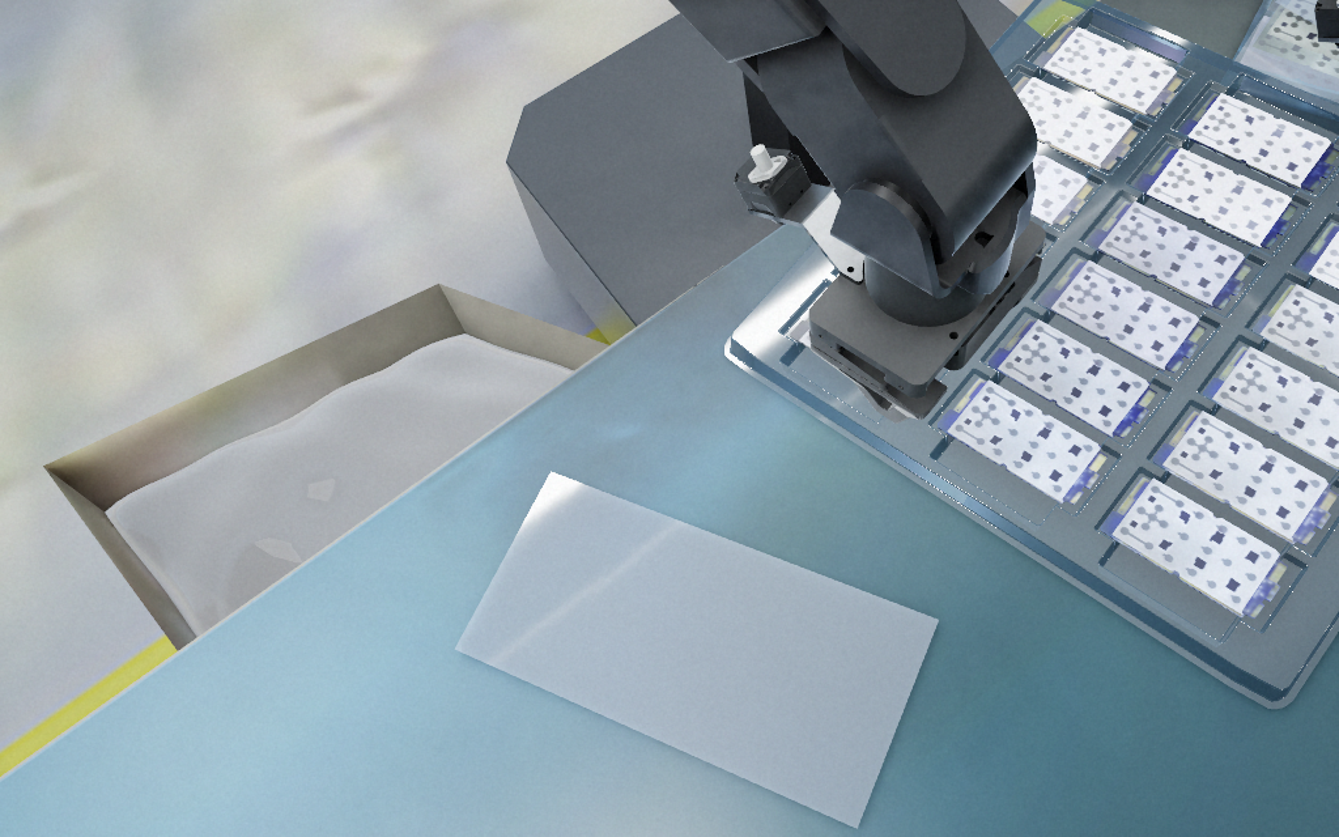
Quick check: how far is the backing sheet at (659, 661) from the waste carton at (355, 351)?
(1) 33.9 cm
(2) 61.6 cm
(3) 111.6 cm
2
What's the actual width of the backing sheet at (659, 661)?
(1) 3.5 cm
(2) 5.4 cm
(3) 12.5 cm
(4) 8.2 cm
3
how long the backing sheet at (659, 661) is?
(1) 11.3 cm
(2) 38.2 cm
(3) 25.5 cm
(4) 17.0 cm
3
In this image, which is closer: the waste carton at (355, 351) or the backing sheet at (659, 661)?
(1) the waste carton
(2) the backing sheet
2
